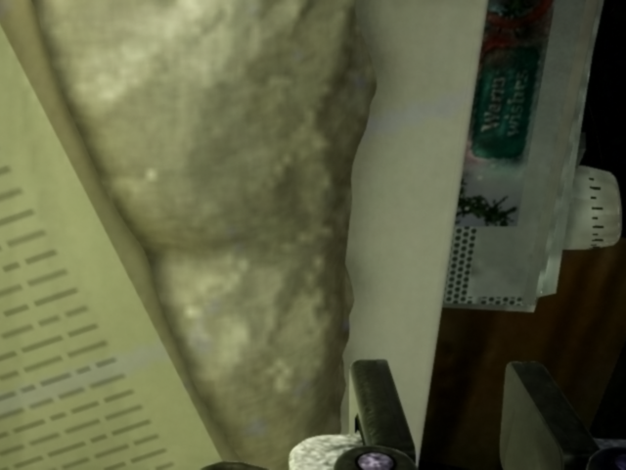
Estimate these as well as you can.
Question: So how far away from us is the point at (142, 452) in this picture? [inches]
Answer: Approx. 9 in.

Question: What's the camera's distance to the point at (209, 372)? [inches]
Answer: Approx. 9 in.

Question: For this image, determine the depth of the point at (46, 41). [inches]
Answer: Approx. 7 in.

Question: At what distance from the camera does the point at (38, 280) appear? [inches]
Answer: Approx. 7 in.

Question: the camera and the point at (191, 59) less than 15 in apart?
Answer: Yes.

Question: Say which is nearer to the lens: the point at (296, 308) or the point at (80, 245).
Answer: The point at (80, 245).

